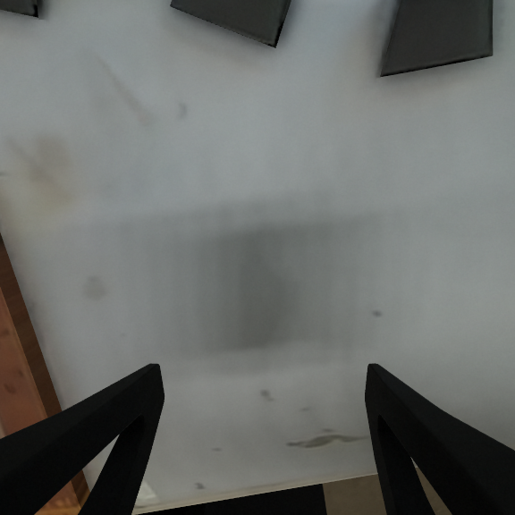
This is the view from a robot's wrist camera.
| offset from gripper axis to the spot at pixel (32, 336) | left 0.115 m, down 0.021 m |
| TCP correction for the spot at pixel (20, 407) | left 0.121 m, down 0.052 m |
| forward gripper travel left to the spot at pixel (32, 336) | 0.054 m |
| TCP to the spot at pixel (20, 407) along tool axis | 0.042 m |
